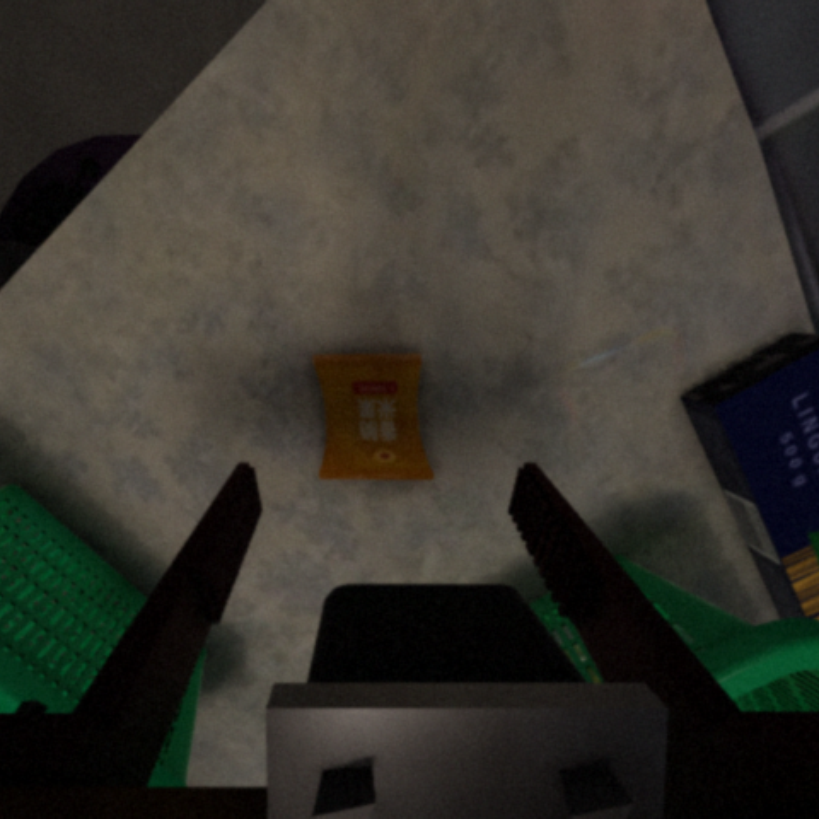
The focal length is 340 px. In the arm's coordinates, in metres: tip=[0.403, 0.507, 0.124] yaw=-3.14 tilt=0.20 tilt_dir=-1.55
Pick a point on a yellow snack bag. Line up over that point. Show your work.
Yellow snack bag: at (367, 432)
Where the gripper would land: (380, 426)
Gap right in the picture: about -0.007 m
Gap up in the picture: about -0.004 m
Picture right, in the arm's axes = (cos(yaw), sin(yaw)) = (cos(-3.14), sin(-3.14)) = (-1.000, -0.002)
Picture up, in the arm's axes = (-sin(yaw), cos(yaw)) = (0.002, -1.000)
Move = gap right * picture right + gap up * picture up = -0.007 * (-1.000, -0.002) + (-0.004) * (0.002, -1.000) = (0.007, 0.004) m
Goal = tip + move = (0.403, 0.507) + (0.007, 0.004) = (0.410, 0.511) m
Distance to move = sqrt(0.007^2 + 0.004^2) = 0.008 m
Lined up to begin with (within 0.02 m)? 0.008 < 0.02, so yes
